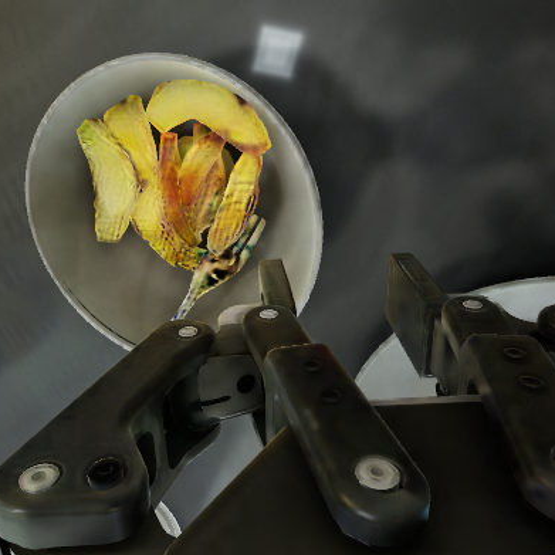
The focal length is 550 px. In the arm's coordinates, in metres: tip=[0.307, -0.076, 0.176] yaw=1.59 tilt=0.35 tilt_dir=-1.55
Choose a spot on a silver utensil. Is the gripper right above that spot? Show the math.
Silver utensil: at (207, 273)
Going straight down, the gripper lands at: (374, 195)
Error right in the picture ≈ -0.074 m
Error up in the picture ≈ -0.032 m
Picture right, in the arm's axes = (cos(yaw), sin(yaw)) = (cos(1.59), sin(1.59)) = (-0.019, 1.000)
Picture up, in the arm's axes = (-sin(yaw), cos(yaw)) = (-1.000, -0.019)
Move = error right × picture right + error up × picture up = -0.074 × (-0.019, 1.000) + (-0.032) × (-1.000, -0.019) = (0.033, -0.073) m
Goal = tip + move = (0.307, -0.076) + (0.033, -0.073) = (0.340, -0.149) m
Distance to move = √(0.033² + (-0.073)²) = 0.080 m
Lined up (within 0.02 m)? 0.080 ≥ 0.02, so no
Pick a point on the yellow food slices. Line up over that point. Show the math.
Yellow food slices: at (180, 198)
Going straight down, the gripper lands at: (374, 195)
Error right in the picture ≈ -0.089 m
Error up in the picture ≈ 0.004 m
Picture right, in the arm's axes = (cos(yaw), sin(yaw)) = (cos(1.59), sin(1.59)) = (-0.019, 1.000)
Picture up, in the arm's axes = (-sin(yaw), cos(yaw)) = (-1.000, -0.019)
Move = error right × picture right + error up × picture up = -0.089 × (-0.019, 1.000) + 0.004 × (-1.000, -0.019) = (-0.002, -0.089) m
Goal = tip + move = (0.307, -0.076) + (-0.002, -0.089) = (0.305, -0.165) m
Distance to move = √((-0.002)² + (-0.089)²) = 0.089 m
Lined up to begin with (within 0.02 m)? 0.089 ≥ 0.02, so no
